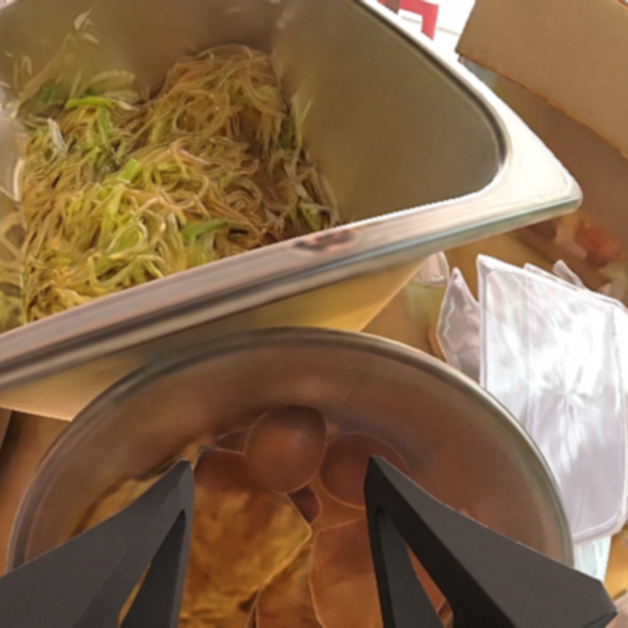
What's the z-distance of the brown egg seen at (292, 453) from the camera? 164 millimeters.
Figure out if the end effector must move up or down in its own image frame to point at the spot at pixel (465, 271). Up.
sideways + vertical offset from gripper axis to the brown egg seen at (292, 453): 6 millimeters to the right, then 32 millimeters down.
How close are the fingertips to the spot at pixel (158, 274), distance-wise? 124 millimeters.
